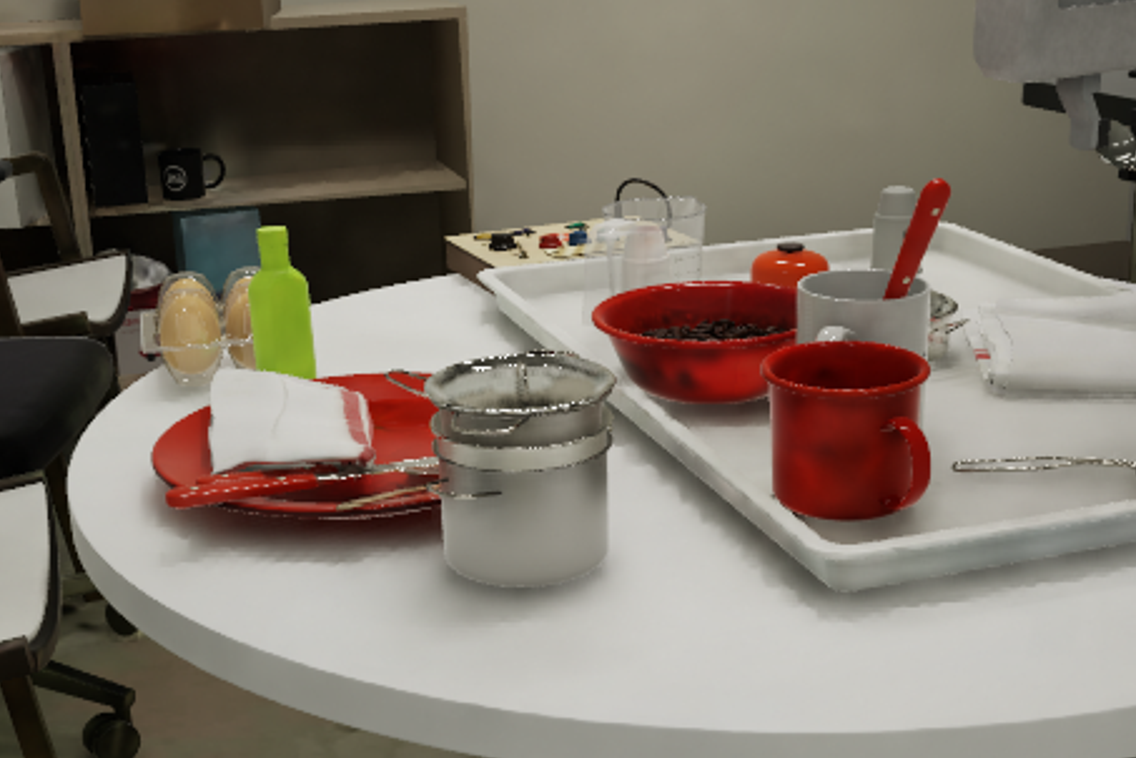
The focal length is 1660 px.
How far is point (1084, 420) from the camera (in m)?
1.057
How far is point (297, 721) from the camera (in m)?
2.237
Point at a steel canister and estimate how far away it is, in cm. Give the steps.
Pixel: (545, 523)
Edge pixels: (441, 516), (609, 504)
Size in the image = sqrt((609 - 441)^2 + (516 - 504)^2) = 168 px
Actual size ≈ 8.8 cm
Distance = focal length * actual size / size in the image = 1660 * 8.8 / 168 = 87.0 cm
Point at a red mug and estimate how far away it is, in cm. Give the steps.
Pixel: (868, 445)
Edge pixels: (769, 431), (922, 431)
Size in the image = 922 - 769 = 153 px
Actual size ≈ 8.7 cm
Distance = focal length * actual size / size in the image = 1660 * 8.7 / 153 = 94.4 cm
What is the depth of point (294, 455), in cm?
95.7
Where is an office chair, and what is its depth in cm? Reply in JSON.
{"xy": [6, 395], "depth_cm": 209.1}
